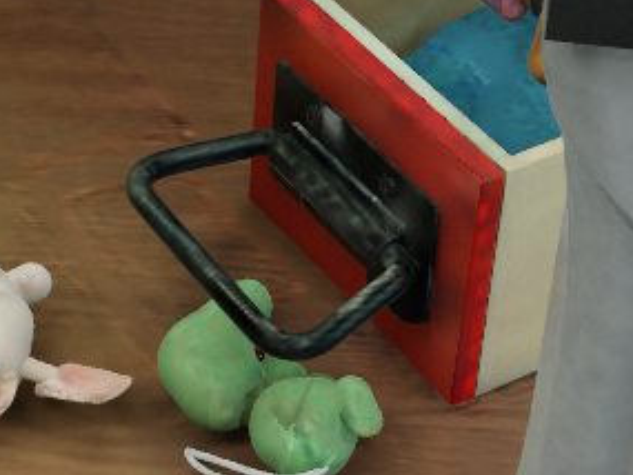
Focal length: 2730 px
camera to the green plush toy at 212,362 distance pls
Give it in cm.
about 79.1 centimetres
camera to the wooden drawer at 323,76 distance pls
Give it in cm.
about 82.4 centimetres
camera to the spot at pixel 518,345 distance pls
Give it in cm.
about 82.4 centimetres
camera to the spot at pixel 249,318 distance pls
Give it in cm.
about 77.8 centimetres
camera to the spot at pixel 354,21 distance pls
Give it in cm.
about 82.6 centimetres
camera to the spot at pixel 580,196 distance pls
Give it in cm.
about 38.1 centimetres
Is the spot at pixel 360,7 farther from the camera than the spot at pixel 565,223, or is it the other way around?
the spot at pixel 360,7
